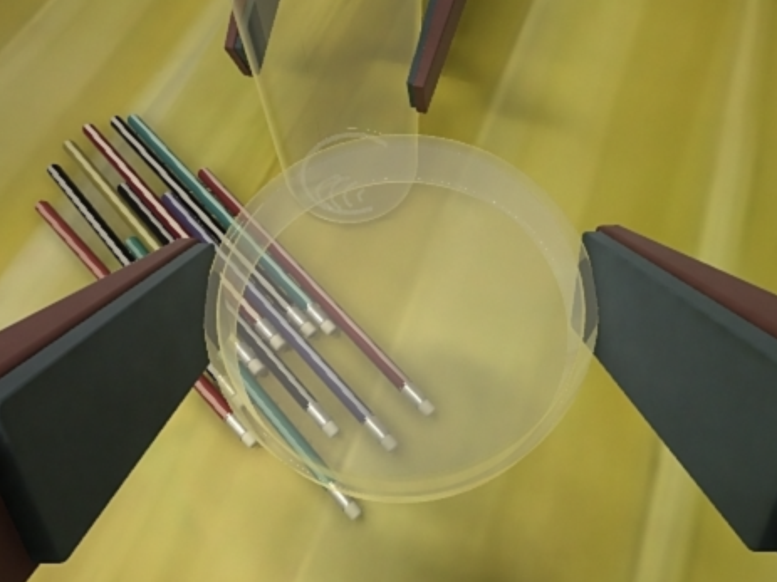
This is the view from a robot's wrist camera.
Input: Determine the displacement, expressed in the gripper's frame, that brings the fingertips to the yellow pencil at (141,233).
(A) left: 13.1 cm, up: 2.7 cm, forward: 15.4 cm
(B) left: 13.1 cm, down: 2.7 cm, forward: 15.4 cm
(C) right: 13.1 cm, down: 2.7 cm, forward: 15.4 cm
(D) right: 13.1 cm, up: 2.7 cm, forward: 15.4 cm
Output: (B) left: 13.1 cm, down: 2.7 cm, forward: 15.4 cm
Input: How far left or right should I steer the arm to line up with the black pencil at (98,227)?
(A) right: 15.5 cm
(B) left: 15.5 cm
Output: (B) left: 15.5 cm
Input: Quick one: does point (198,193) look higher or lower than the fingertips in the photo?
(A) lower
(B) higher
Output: (B) higher
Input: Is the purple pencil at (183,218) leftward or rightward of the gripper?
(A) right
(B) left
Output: (B) left
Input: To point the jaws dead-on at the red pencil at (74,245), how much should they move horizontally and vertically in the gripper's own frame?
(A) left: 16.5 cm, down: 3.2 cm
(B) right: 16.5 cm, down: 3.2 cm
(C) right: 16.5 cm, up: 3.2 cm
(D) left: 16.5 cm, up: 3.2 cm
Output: (A) left: 16.5 cm, down: 3.2 cm
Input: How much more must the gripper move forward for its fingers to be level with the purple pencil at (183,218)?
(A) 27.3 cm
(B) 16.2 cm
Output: (B) 16.2 cm
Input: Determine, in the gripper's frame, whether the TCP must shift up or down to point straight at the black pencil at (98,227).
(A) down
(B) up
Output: (A) down
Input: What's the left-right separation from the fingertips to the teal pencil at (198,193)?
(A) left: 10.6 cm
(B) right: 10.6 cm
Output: (A) left: 10.6 cm
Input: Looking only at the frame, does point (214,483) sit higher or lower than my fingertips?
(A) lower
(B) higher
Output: (A) lower
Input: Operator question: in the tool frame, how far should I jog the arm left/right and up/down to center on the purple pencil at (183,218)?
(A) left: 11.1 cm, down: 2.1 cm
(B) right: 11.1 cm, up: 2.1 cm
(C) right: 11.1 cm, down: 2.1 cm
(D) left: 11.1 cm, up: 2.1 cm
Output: (A) left: 11.1 cm, down: 2.1 cm
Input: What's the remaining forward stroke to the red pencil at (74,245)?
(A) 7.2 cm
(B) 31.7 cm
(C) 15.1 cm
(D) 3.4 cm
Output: (C) 15.1 cm
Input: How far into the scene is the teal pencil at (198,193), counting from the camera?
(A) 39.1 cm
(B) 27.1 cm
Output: (B) 27.1 cm
